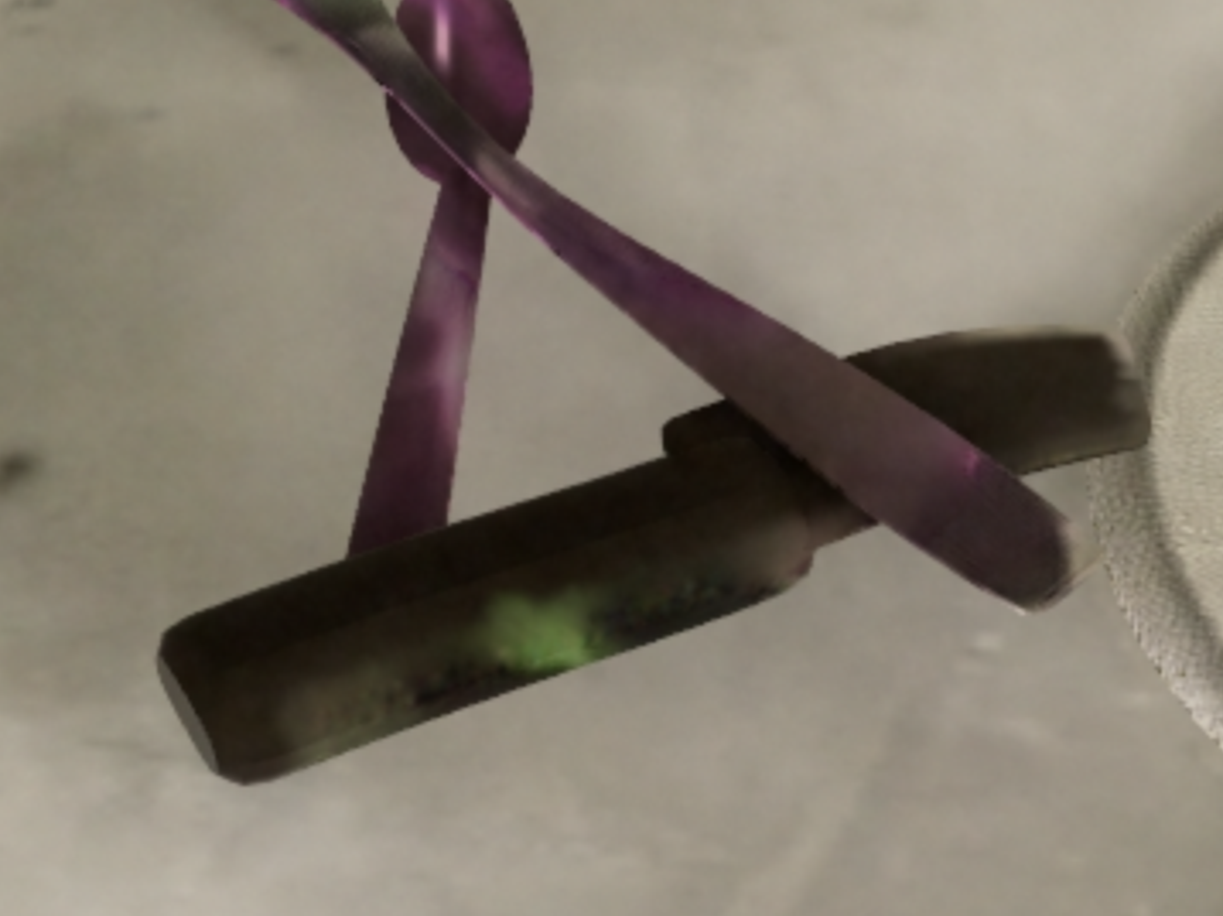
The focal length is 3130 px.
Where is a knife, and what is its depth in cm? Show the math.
Position in the image: (380, 630)
Edge pixels: (184, 727), (812, 471)
Size in the image = √((812 - 184)² + (727 - 471)²) = 678 px
Actual size ≈ 7.3 cm
Depth = focal length × actual size / size in the image = 3130 × 7.3 / 678 = 33.7 cm
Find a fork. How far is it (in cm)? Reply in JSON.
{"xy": [927, 459], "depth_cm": 33.8}
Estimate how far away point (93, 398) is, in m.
0.359
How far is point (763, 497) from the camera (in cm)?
33.7
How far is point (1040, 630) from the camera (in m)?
0.342
